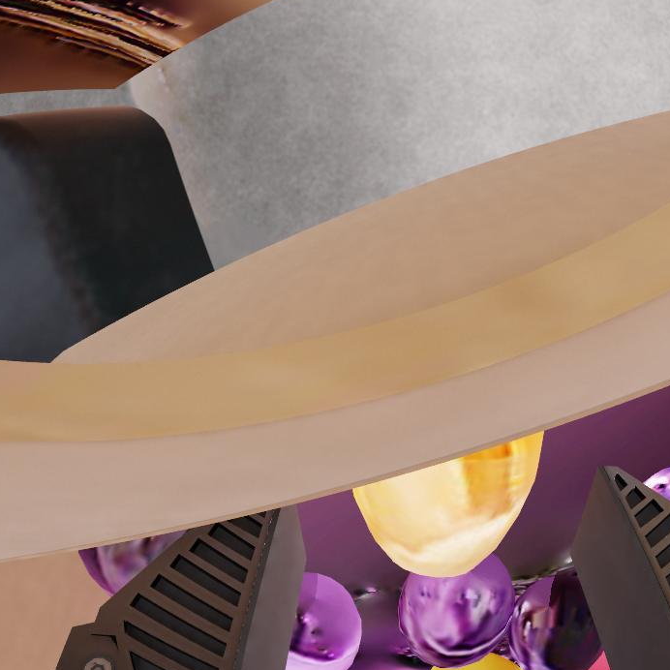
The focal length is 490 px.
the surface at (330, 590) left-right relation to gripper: Left
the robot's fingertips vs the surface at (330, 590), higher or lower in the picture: Higher
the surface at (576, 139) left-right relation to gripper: Right
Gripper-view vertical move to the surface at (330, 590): Down
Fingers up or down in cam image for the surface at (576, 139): Up
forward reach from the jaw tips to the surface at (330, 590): 1.0 cm
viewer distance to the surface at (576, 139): 13.4 cm
